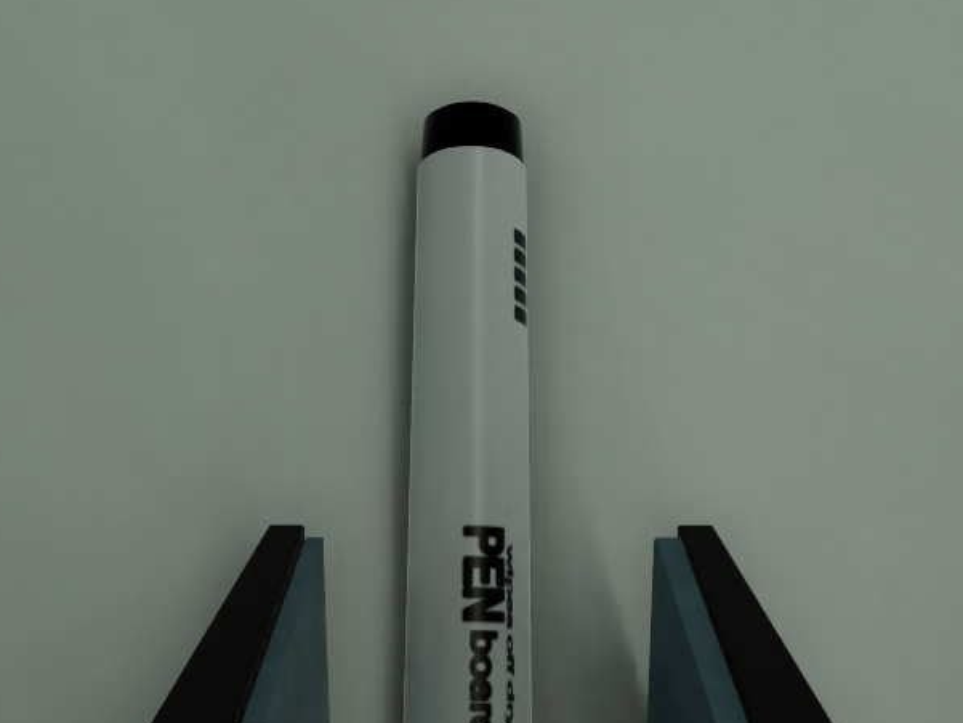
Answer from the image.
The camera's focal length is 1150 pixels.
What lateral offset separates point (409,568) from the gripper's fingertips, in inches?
Left: 0.4 inches

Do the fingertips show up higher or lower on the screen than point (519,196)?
Lower

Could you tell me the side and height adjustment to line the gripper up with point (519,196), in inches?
Right: 0.2 inches, up: 1.9 inches

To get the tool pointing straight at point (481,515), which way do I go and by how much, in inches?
Left: 0.0 inches, up: 0.4 inches

